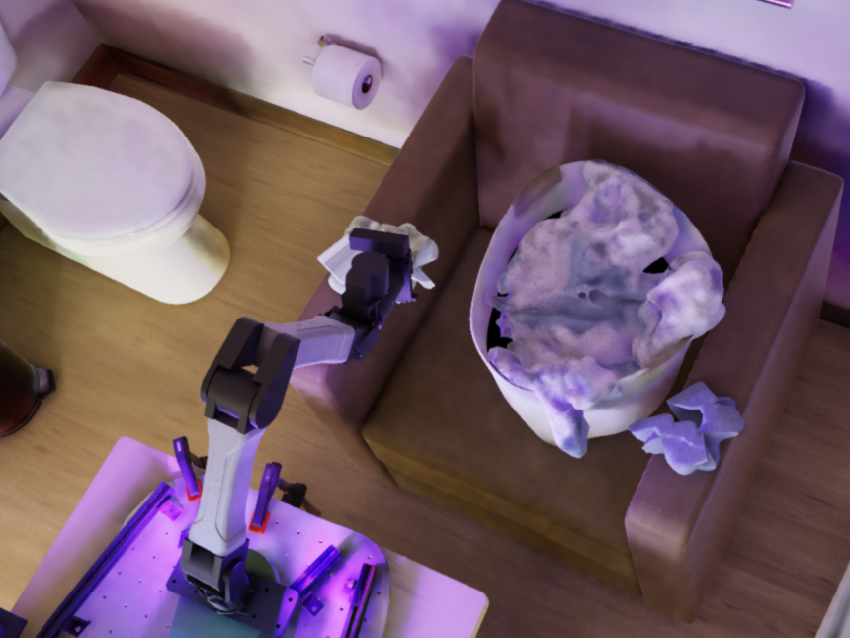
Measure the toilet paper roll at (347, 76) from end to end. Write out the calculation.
True size ≈ 15.1 cm
Edge pixels: (314, 65), (377, 87)
Apparent size = √((377 − 314)² + (87 − 65)²) = 67 px
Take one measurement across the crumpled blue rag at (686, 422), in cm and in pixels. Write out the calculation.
True size ≈ 12.9 cm
Edge pixels: (670, 398), (715, 467)
Apparent size = √((715 − 670)² + (467 − 398)²) = 82 px
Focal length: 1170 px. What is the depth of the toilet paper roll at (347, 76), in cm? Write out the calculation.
Depth = focal length × true size ÷ apparent size = 1170 × 15.1 ÷ 67 = 263.7 cm
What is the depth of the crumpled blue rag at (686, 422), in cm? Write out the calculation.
Depth = focal length × true size ÷ apparent size = 1170 × 12.9 ÷ 82 = 184.1 cm
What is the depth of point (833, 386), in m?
2.554
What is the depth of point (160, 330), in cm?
289.6
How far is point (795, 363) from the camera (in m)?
2.326
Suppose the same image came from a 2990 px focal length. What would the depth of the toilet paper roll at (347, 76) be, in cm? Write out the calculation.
Depth = focal length × true size ÷ apparent size = 2990 × 15.1 ÷ 67 = 673.9 cm
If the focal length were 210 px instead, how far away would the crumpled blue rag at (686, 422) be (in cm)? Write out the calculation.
Depth = focal length × true size ÷ apparent size = 210 × 12.9 ÷ 82 = 33.0 cm
